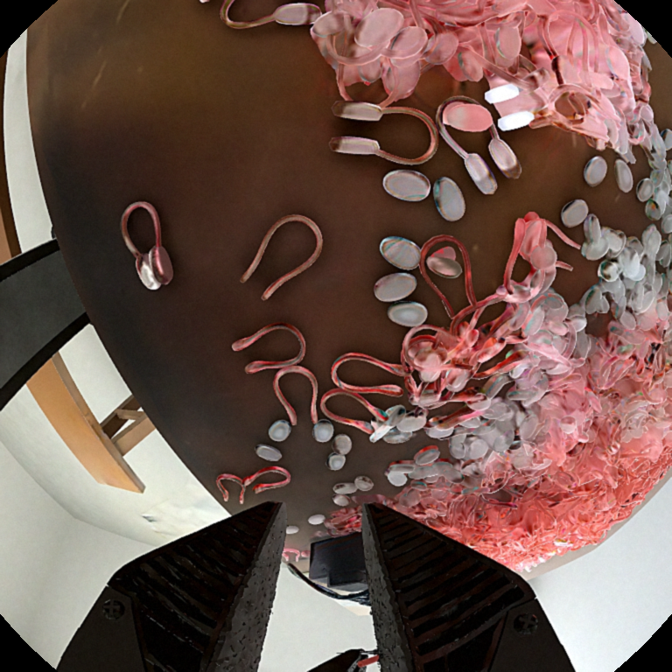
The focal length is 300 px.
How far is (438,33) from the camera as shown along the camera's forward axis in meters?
0.061

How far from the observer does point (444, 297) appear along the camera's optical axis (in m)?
0.122

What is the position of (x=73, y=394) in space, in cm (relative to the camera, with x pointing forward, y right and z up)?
(53.9, -65.4, -14.5)

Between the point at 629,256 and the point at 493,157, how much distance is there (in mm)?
100

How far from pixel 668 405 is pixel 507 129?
0.243 meters

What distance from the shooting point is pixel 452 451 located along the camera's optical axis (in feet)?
0.577

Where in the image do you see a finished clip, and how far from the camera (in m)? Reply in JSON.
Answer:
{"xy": [367, 145], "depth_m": 0.086}

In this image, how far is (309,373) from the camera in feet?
0.474

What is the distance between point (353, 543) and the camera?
236 millimetres

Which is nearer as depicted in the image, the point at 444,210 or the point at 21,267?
the point at 444,210

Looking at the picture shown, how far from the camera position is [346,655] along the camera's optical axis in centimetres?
14.8

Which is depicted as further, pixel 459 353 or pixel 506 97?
pixel 459 353

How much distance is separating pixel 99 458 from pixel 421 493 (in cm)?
93.7

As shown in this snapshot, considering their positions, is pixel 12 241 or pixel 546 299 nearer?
pixel 546 299

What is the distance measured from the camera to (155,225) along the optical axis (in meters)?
0.104

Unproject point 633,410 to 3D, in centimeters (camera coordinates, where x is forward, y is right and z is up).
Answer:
(13.5, 21.5, -5.4)

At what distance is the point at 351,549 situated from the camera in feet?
0.765

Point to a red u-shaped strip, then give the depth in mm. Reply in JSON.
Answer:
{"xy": [257, 487], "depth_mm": 200}

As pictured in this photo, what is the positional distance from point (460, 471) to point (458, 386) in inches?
3.01
